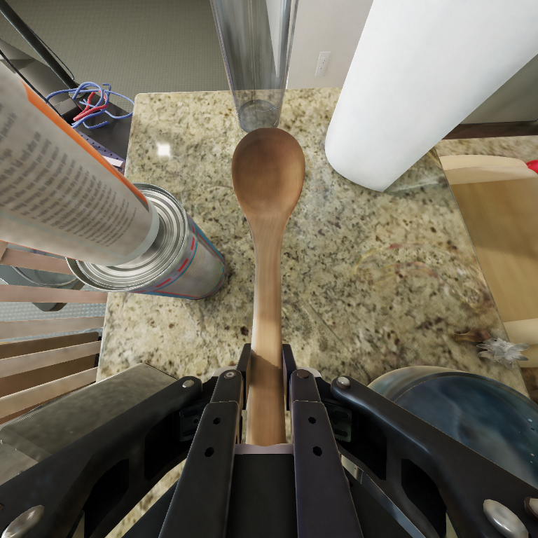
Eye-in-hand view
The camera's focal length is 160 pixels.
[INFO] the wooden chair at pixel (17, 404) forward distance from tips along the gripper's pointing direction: 8.5 cm
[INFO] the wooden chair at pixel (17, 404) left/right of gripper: Left
